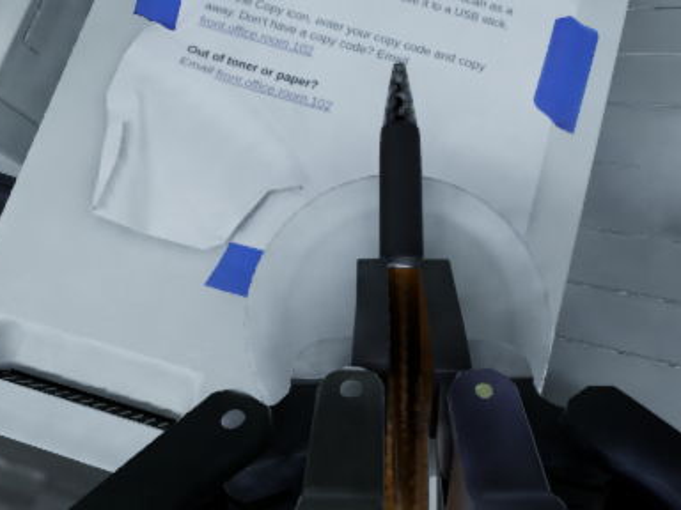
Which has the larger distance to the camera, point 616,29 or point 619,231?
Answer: point 619,231
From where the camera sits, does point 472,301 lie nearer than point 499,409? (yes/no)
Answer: No.
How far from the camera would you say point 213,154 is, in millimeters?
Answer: 263
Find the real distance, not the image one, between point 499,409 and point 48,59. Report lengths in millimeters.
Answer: 312
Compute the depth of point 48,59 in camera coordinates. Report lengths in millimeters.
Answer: 300
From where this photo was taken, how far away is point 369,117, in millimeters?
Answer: 271
